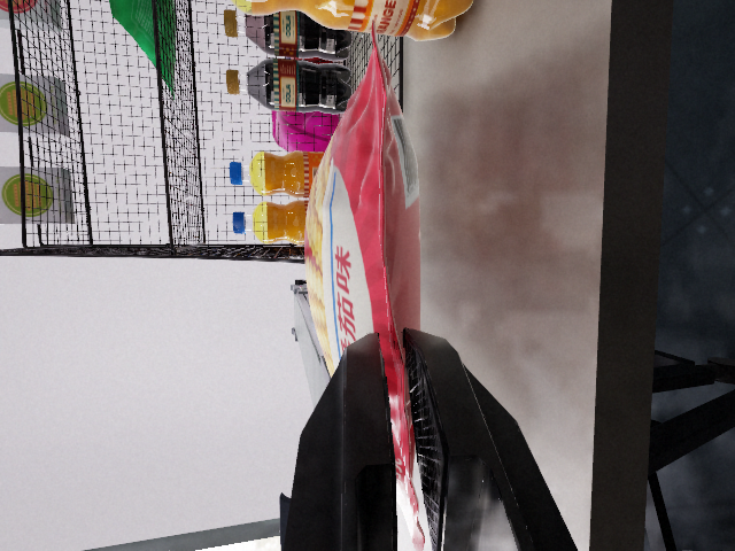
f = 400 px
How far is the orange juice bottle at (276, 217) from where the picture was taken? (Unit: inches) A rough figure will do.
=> 20 inches
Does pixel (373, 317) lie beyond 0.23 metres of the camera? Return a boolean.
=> false
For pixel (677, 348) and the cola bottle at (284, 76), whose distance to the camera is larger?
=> pixel (677, 348)
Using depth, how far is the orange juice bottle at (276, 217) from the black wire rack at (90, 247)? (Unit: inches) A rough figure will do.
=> 10 inches
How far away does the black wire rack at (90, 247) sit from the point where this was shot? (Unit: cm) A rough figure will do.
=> 53 centimetres
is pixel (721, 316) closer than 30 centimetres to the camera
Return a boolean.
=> false
